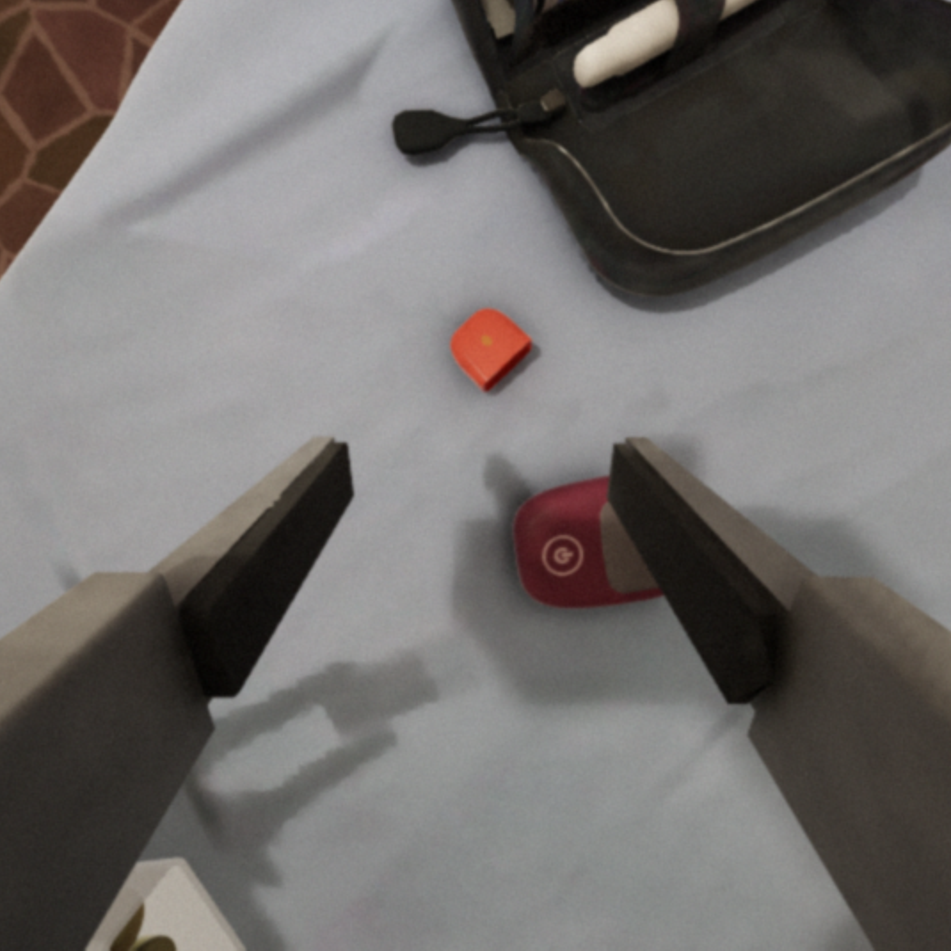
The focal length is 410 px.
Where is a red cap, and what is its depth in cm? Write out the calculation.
Position in the image: (491, 336)
Opposite edges: (463, 371), (512, 322)
Size in the image = √((512 - 463)² + (371 - 322)²) = 69 px
Actual size ≈ 2.8 cm
Depth = focal length · actual size / size in the image = 410 · 2.8 / 69 = 16.6 cm
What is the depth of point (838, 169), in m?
0.168
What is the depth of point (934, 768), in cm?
2.6
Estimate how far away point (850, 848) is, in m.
0.032
